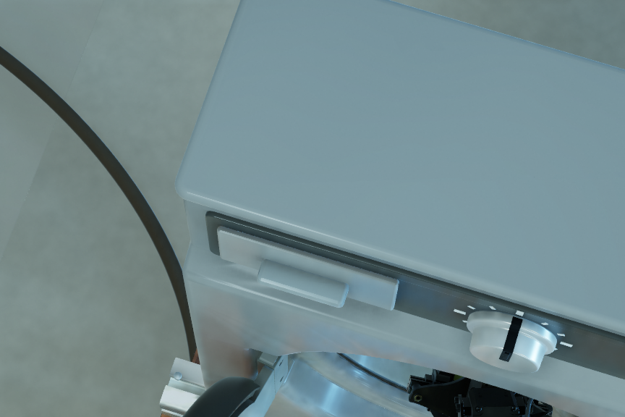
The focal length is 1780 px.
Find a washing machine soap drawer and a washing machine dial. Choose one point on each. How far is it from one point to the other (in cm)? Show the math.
Washing machine soap drawer: pixel (329, 276), depth ≈ 96.8 cm
Washing machine dial: pixel (494, 341), depth ≈ 94.9 cm
Gap across the image ≈ 9.5 cm
Depth gap = 96.8 - 94.9 = 1.9 cm
Total distance = sqrt(gap across the image^2 + depth gap^2) = sqrt(9.5^2 + 1.9^2) = 9.7 cm
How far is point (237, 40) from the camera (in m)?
0.959
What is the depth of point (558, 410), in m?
1.259
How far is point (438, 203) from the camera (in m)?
0.934
